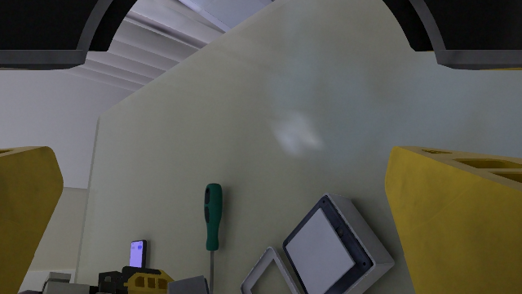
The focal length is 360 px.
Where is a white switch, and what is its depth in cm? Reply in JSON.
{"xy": [345, 268], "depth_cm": 31.8}
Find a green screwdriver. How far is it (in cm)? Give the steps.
Location: (210, 199)
Edge pixels: (213, 182), (213, 289)
Size in the image = 289 − 182 = 107 px
True size ≈ 15.9 cm
Distance = focal length × true size / size in the image = 360 × 15.9 / 107 = 53.5 cm
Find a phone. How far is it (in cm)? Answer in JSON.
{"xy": [134, 256], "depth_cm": 78.1}
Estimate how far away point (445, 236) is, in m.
0.074
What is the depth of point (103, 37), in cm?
1.6
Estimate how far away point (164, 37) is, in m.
1.937
